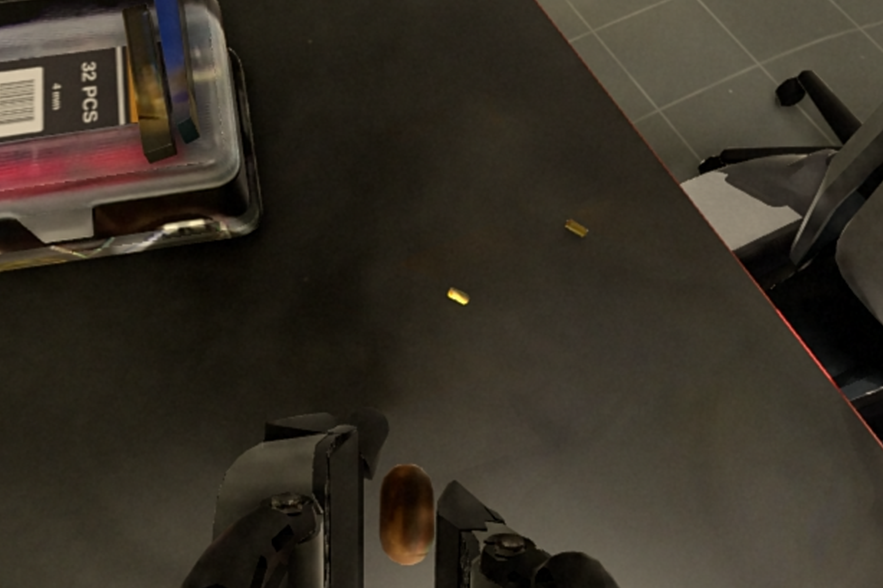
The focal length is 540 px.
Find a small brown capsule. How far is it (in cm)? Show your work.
Location: (410, 495)
Edge pixels: (406, 464), (406, 564)
Size in pixels = 564 - 464 = 100 px
Physical size ≈ 2.5 cm
Depth = focal length · physical size / size in pixels = 540 · 2.5 / 100 = 13.5 cm
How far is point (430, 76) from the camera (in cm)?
30.1
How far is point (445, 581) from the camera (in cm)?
12.2
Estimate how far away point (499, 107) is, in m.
0.294
